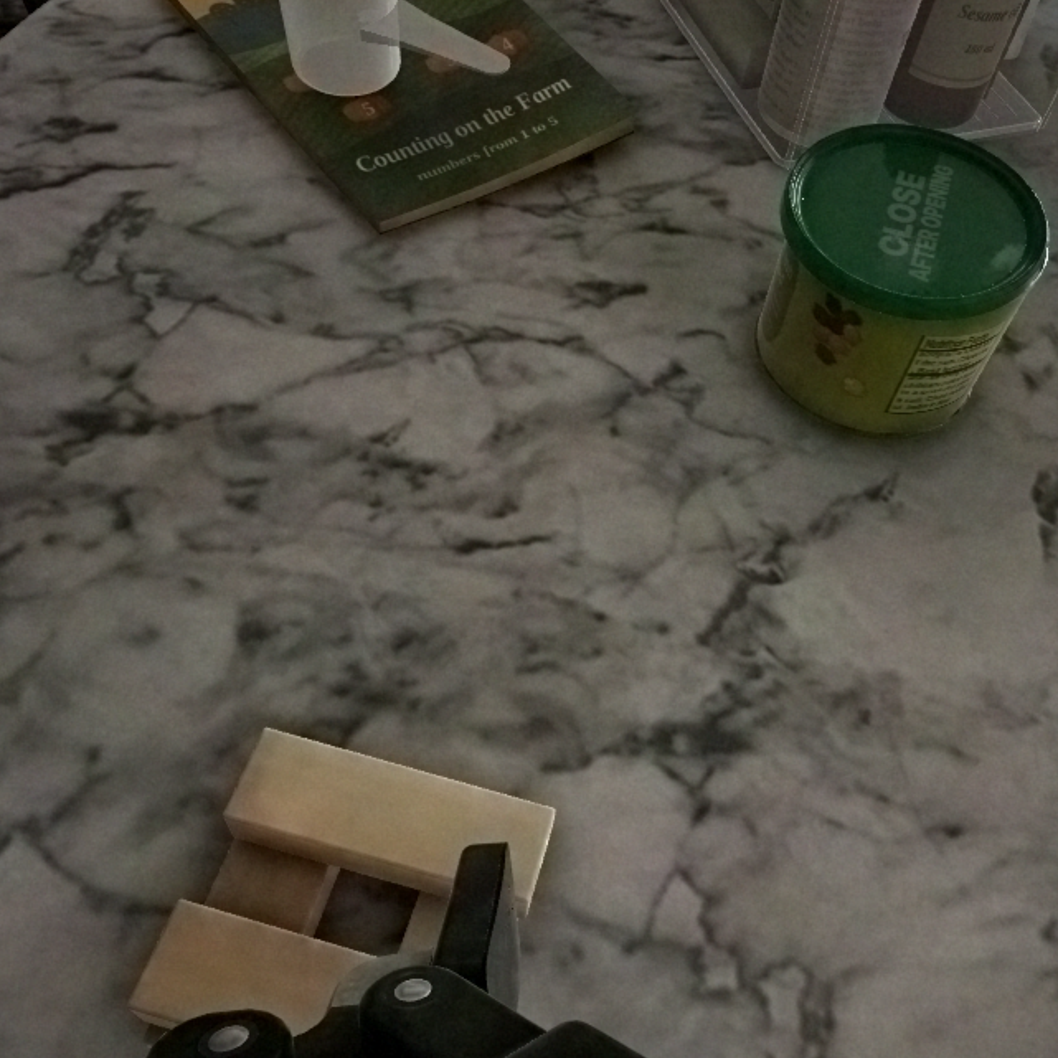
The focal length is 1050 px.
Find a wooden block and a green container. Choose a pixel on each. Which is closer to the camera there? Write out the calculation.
Wooden block: pixel (434, 819), depth ≈ 25.3 cm
Green container: pixel (948, 208), depth ≈ 34.4 cm
Depths: 25.3 < 34.4
Closer: wooden block
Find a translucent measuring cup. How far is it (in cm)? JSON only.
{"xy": [350, 47], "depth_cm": 41.2}
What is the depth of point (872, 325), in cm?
33.8
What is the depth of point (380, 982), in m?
0.115
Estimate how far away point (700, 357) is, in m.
0.390
